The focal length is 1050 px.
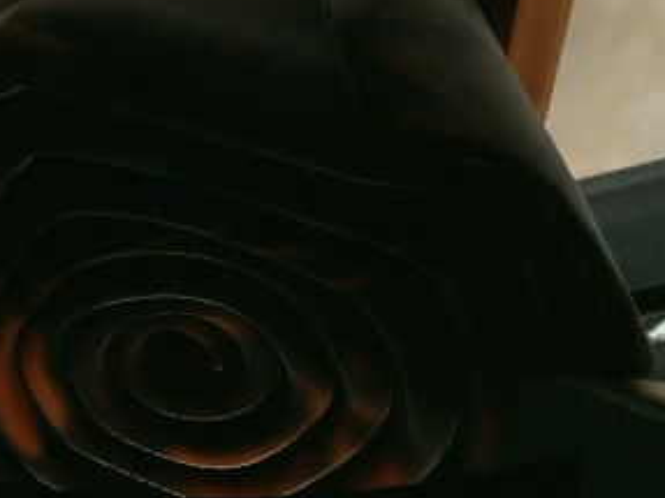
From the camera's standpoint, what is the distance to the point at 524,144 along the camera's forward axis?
0.097m

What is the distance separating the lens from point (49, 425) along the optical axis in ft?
0.423

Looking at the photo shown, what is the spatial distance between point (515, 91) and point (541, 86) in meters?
0.030

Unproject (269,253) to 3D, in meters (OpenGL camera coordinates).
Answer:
(-0.006, 0.000, -0.100)

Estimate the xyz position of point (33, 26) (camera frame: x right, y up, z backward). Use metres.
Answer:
(-0.025, 0.018, -0.085)

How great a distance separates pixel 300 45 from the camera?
10.1 centimetres

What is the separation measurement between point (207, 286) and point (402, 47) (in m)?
0.031

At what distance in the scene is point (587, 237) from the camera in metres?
0.097

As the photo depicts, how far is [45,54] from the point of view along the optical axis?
0.082 meters

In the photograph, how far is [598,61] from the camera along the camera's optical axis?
198mm

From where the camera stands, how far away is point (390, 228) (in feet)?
0.316

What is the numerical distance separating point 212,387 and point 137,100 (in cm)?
5.7

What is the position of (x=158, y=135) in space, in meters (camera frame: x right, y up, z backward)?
(-0.015, 0.010, -0.091)

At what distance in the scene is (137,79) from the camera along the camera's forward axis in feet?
0.271

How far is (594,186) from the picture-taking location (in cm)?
21.7
